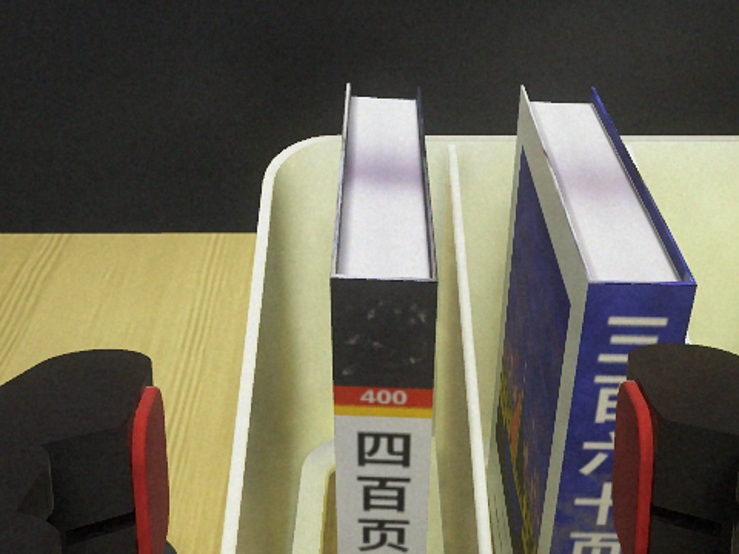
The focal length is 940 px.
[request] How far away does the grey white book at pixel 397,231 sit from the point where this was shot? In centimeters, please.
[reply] 30.8 cm
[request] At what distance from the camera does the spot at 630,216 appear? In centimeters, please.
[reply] 31.9 cm
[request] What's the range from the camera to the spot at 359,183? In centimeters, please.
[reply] 33.4 cm
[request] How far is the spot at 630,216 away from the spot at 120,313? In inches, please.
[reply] 17.8 in
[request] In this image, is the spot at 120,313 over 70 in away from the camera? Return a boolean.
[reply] false
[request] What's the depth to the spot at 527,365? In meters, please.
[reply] 0.388 m
